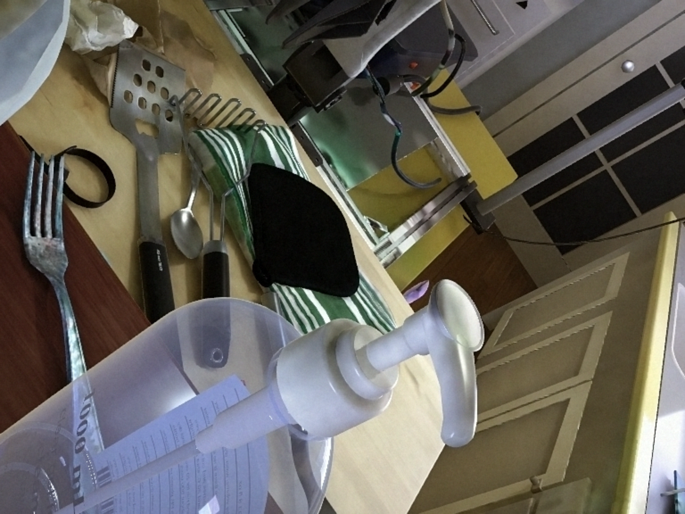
Question: Find the distance between pixel (90, 240) and the camera. No need to be exact.
Answer: around 45 centimetres

Question: Report the depth value at the black band at pixel (66, 190). No need to be exact.
Answer: around 64 centimetres

Question: the camera and the slotted turner at pixel (149, 147) less than 110 centimetres apart? Return a boolean.
Answer: true

Question: Of the black pot holder at pixel (311, 225) and the fork at pixel (40, 257), is the latter farther from the camera? Return a boolean.
Answer: false

Question: Which is nearer to the camera, would you say: the metal spoon at pixel (182, 228) or pixel (631, 388)?
Answer: the metal spoon at pixel (182, 228)

Question: Compute the depth of the kitchen utensil at pixel (216, 276) in camera coordinates. No need to be exact.
Answer: around 71 centimetres

Question: How much extra distance from the camera does pixel (657, 464) have compared with pixel (192, 11)? No need to be exact.
Answer: around 48 centimetres

